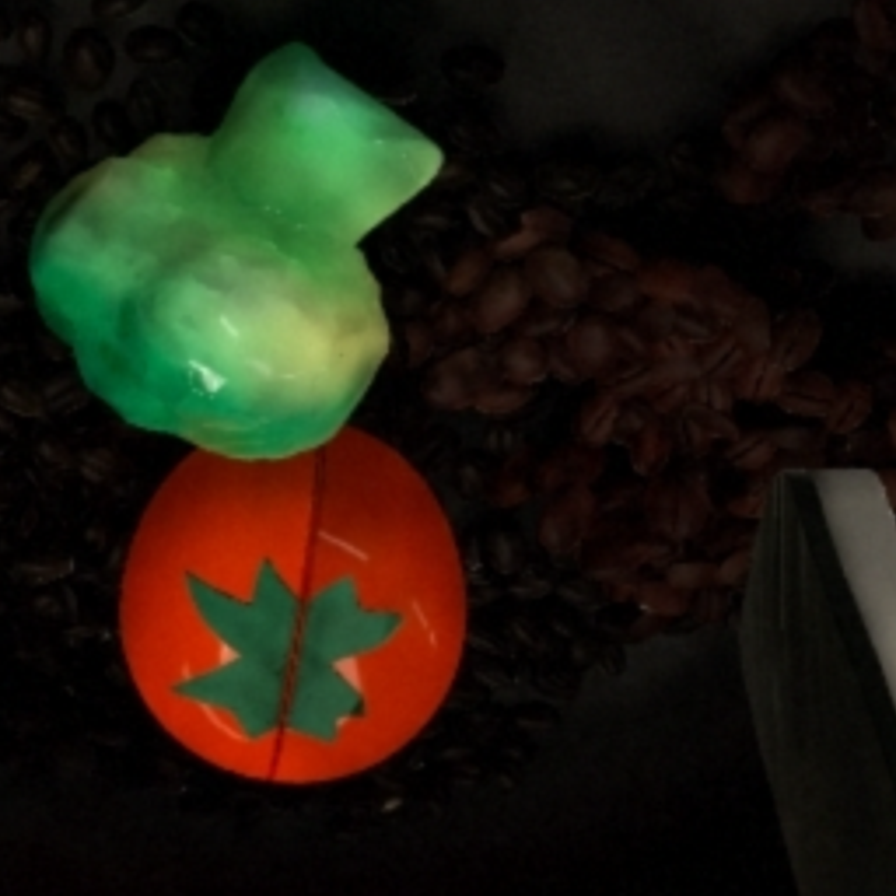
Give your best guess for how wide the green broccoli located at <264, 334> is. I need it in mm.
Approx. 46 mm
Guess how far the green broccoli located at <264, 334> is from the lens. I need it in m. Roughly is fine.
Approx. 0.21 m
